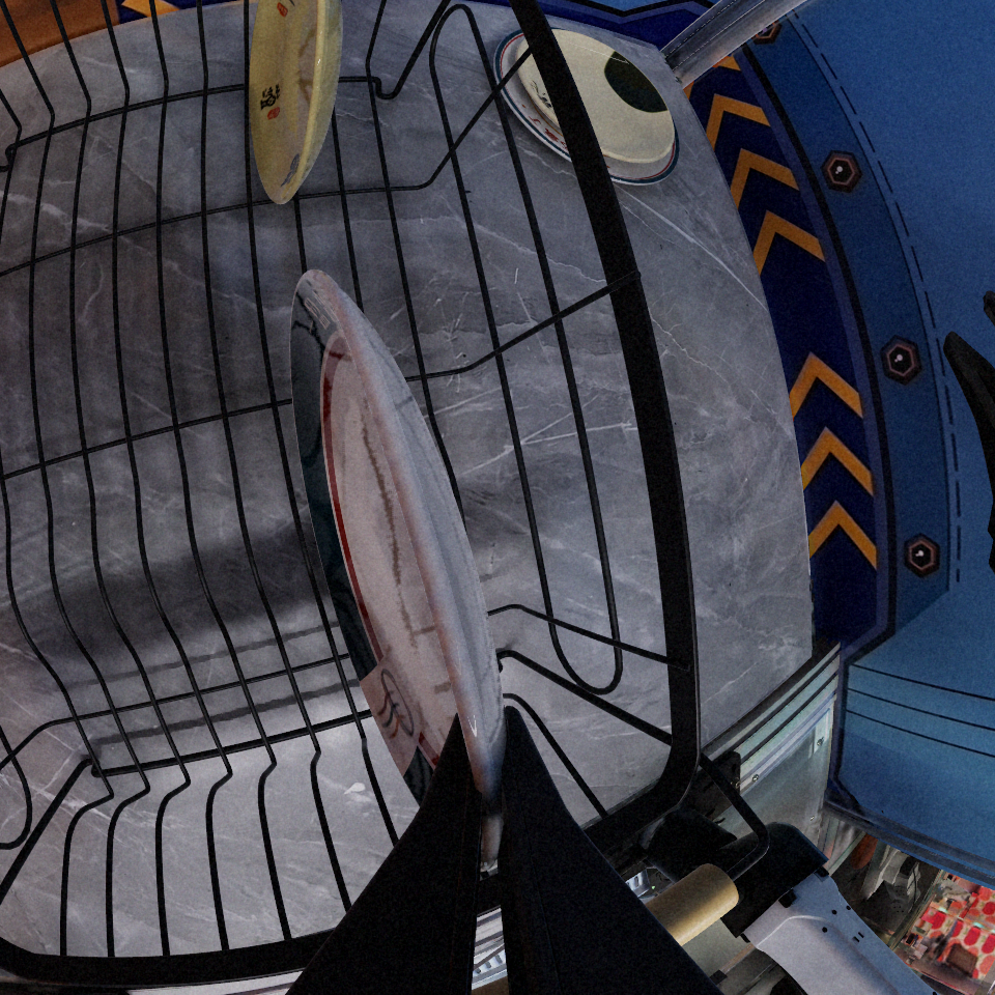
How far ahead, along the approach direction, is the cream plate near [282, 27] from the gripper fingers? 21.0 centimeters more.
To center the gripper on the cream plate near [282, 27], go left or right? Hmm, left.
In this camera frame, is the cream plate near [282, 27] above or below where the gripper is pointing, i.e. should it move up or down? The answer is up.
